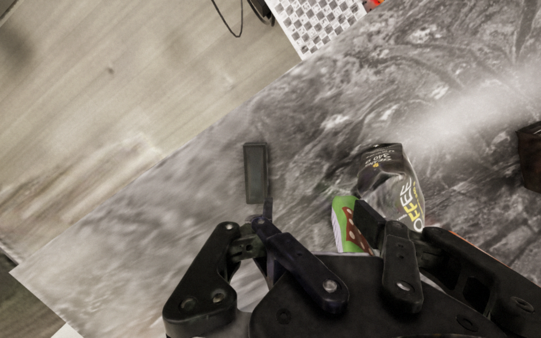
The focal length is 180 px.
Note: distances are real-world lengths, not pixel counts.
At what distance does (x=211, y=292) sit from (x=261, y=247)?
49 millimetres

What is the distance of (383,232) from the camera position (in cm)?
11.9

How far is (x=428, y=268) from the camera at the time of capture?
0.11 meters

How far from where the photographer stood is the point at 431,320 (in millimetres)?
62

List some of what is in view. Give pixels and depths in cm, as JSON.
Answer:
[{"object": "small black box", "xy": [260, 164], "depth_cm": 34.9}]

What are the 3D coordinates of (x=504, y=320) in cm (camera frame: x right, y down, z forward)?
(8.1, 5.2, 6.4)

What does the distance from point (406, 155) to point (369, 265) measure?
0.27m

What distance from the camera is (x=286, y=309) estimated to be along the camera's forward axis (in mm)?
64

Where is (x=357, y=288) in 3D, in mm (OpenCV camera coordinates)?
(34, 47, 73)

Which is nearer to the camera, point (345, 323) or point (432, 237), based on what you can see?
point (345, 323)

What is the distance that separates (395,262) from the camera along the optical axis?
7.8 cm

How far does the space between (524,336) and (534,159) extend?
1.570ft

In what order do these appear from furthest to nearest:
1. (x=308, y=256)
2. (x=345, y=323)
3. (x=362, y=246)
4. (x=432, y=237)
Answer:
(x=362, y=246), (x=432, y=237), (x=308, y=256), (x=345, y=323)

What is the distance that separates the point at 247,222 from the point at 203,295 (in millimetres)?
59

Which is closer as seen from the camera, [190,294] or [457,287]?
[190,294]

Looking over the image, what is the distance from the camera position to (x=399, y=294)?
0.06m

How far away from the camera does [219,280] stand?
73mm

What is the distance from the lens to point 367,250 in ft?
0.91
